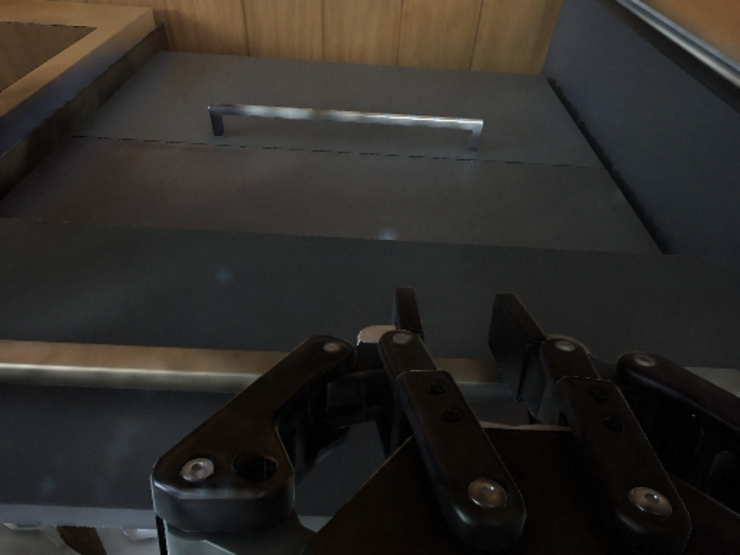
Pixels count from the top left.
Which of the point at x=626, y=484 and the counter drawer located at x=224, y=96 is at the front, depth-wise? the point at x=626, y=484
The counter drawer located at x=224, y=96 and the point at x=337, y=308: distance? 56.9 cm
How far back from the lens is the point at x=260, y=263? 24.9 cm
